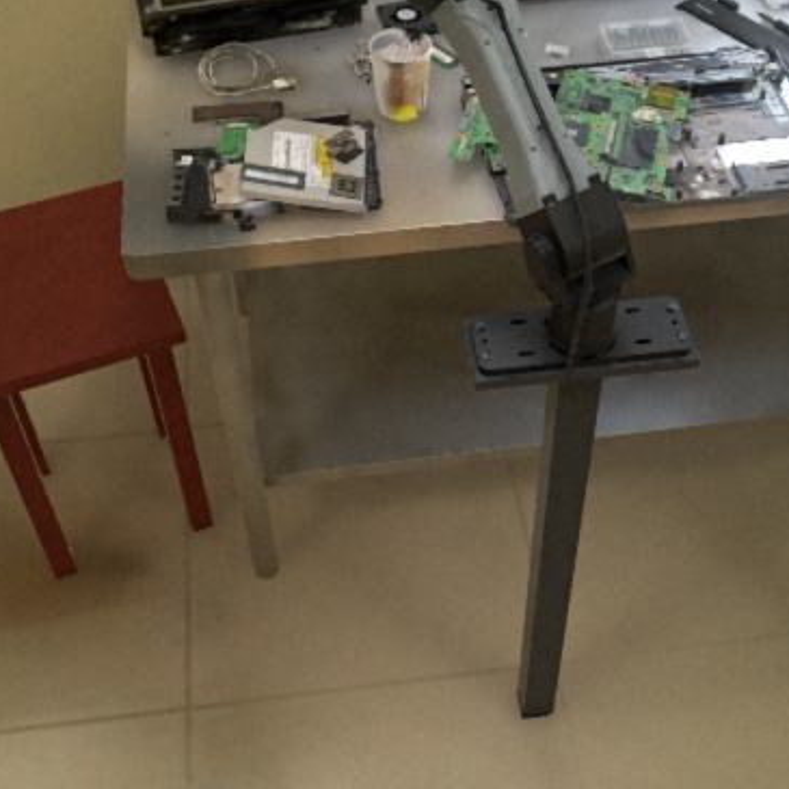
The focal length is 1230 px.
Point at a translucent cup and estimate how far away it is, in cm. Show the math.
Pixel: (394, 59)
Edge pixels: (400, 26), (400, 121)
Span in pixels = 121 - 26 = 95 px
Real span ≈ 10.3 cm
Depth = focal length · real span / span in pixels = 1230 · 10.3 / 95 = 133.4 cm
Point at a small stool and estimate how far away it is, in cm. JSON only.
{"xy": [33, 271], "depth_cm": 157.2}
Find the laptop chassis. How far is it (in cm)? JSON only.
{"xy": [738, 94], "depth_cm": 142.0}
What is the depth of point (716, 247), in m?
2.035
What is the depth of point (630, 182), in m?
1.290
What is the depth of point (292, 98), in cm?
141.7
